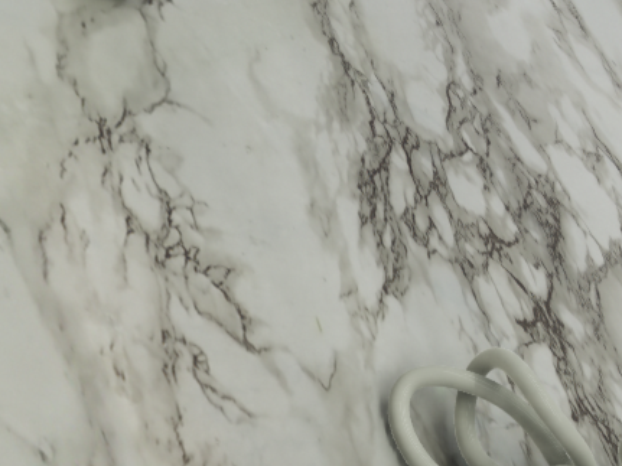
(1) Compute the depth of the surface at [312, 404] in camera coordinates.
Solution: 0.386 m.
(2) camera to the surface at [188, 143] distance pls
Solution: 0.421 m or so.
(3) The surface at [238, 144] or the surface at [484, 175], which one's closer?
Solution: The surface at [238, 144], I think.
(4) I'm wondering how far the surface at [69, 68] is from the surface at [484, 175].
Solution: Roughly 0.203 m in a straight line.
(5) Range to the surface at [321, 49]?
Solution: I'd say 0.512 m.
